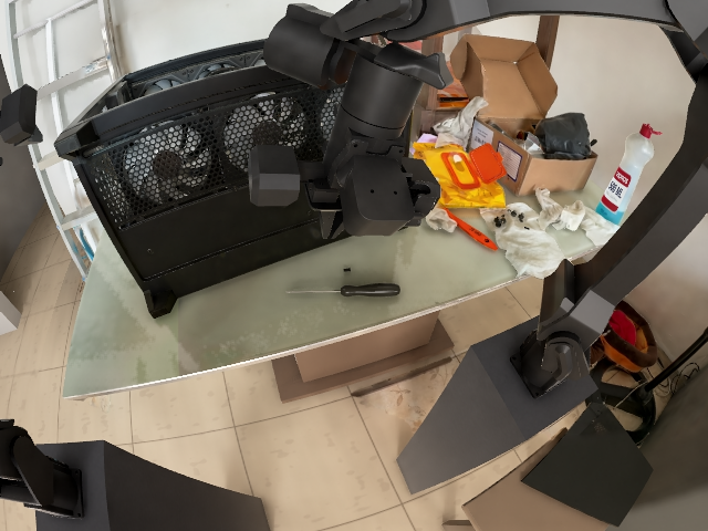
Compute the depth of the metal ladder located at x=111, y=42 in camera coordinates. Use cm. -> 63.7 cm
Compute the depth of the yellow wet wipes pack located at x=482, y=169 in camera coordinates. Use cm. -> 60.8 cm
Compute the depth of the black panel located at x=592, y=466 in camera coordinates. Use cm. -> 52.1 cm
Compute the depth of the large white cloth located at x=512, y=237 in camera coordinates. Use cm. -> 51.7 cm
Compute the depth of point x=439, y=401 in camera coordinates. Use cm. -> 51.4 cm
Compute the depth of point x=70, y=175 in camera coordinates. Use cm. -> 88.7 cm
I'm trying to tell which is farther from the camera, point x=365, y=185 or point x=578, y=152. -> point x=578, y=152
Find the depth of point x=590, y=430. Use cm. -> 58.5 cm
